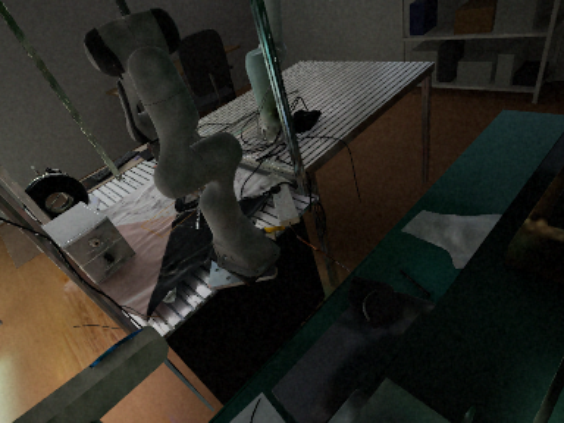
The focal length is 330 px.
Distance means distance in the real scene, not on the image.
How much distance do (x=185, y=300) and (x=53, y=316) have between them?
1783 mm

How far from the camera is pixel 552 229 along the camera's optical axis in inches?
19.42

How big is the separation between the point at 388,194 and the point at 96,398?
220.2 cm

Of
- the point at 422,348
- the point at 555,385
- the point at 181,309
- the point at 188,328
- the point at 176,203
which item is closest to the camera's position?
the point at 555,385

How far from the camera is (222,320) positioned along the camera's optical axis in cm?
122.0

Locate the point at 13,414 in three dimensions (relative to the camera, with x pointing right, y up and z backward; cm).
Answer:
(-140.8, -107.0, -177.5)

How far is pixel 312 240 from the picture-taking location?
220.3 cm

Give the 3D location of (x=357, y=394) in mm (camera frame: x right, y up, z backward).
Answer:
(86, -206, -372)

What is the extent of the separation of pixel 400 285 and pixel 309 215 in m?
1.516

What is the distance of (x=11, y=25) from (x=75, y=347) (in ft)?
5.600

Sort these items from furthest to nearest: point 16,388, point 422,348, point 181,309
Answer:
point 16,388 > point 181,309 > point 422,348

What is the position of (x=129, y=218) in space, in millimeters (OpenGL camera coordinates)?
(-695, -30, -1534)

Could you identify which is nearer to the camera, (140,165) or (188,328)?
(188,328)

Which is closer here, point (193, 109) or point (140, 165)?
point (193, 109)

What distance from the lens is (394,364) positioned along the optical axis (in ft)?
1.478

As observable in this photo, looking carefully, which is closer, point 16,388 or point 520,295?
point 520,295

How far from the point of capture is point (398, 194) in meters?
2.330

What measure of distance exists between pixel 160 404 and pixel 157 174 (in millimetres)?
1309

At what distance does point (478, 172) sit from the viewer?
1179 mm

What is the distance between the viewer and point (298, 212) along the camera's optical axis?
1.258m

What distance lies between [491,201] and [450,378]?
82.2 centimetres

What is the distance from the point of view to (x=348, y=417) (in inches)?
14.03

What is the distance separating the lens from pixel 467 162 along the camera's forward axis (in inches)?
48.72
